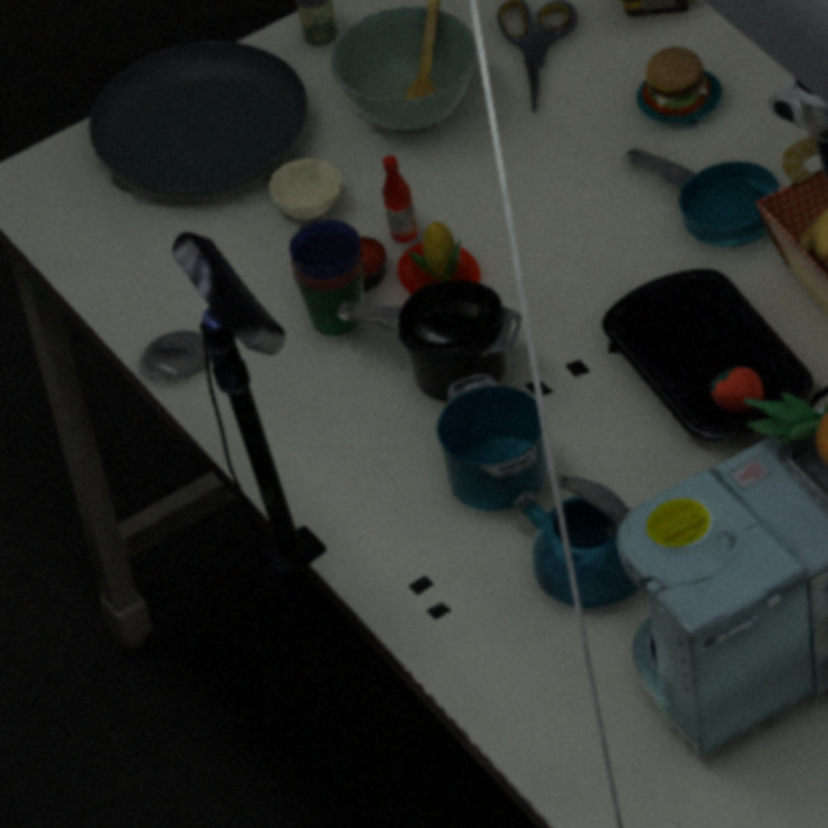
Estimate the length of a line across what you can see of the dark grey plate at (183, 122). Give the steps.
Actual size ≈ 25.5 cm
Edge pixels: (92, 141), (307, 98)
Size in the image = √((307 − 92)² + (141 − 98)²) = 219 px
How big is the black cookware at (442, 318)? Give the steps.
Actual size ≈ 11.0 cm
Edge pixels: (402, 332), (498, 300)
Size in the image = √((498 − 402)² + (332 − 300)²) = 101 px
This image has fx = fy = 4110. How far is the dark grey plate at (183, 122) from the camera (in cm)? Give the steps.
Distance from the camera = focal length × actual size ÷ size in the image = 4110 × 25.5 ÷ 219 = 478.6 cm
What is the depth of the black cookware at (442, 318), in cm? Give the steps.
Distance from the camera = focal length × actual size ÷ size in the image = 4110 × 11.0 ÷ 101 = 447.6 cm
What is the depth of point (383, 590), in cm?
429.4
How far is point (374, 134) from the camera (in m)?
4.78
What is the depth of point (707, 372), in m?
4.47
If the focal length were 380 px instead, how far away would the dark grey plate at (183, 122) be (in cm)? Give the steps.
Distance from the camera = focal length × actual size ÷ size in the image = 380 × 25.5 ÷ 219 = 44.2 cm
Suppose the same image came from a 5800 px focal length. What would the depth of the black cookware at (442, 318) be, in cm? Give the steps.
Distance from the camera = focal length × actual size ÷ size in the image = 5800 × 11.0 ÷ 101 = 631.7 cm
